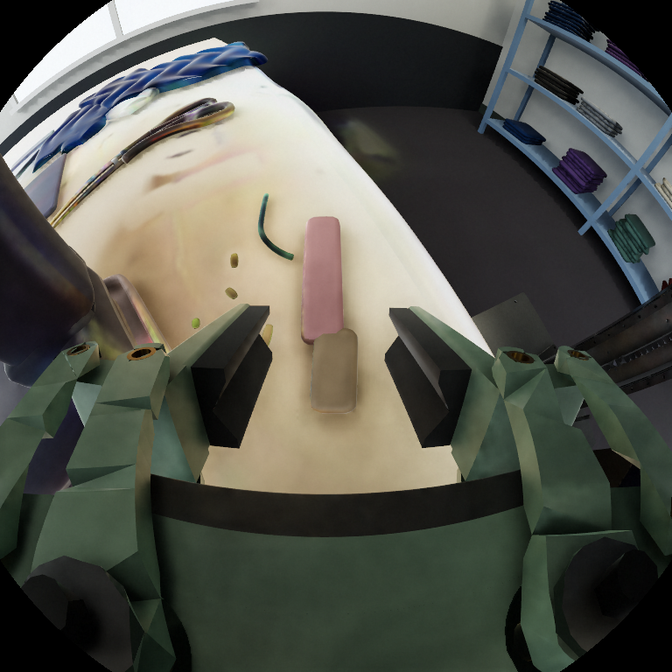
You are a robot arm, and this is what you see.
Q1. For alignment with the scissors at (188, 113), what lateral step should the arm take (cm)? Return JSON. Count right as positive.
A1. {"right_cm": -14.8}

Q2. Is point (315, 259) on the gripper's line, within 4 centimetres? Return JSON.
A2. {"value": true}

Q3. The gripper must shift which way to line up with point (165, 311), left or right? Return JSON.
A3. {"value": "left"}

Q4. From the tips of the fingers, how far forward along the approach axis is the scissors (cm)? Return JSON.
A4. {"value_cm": 17.8}

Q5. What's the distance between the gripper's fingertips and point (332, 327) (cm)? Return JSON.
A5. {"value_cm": 1.1}

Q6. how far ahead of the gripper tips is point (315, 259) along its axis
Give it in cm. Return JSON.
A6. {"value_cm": 3.4}

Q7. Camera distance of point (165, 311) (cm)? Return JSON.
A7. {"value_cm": 12.4}

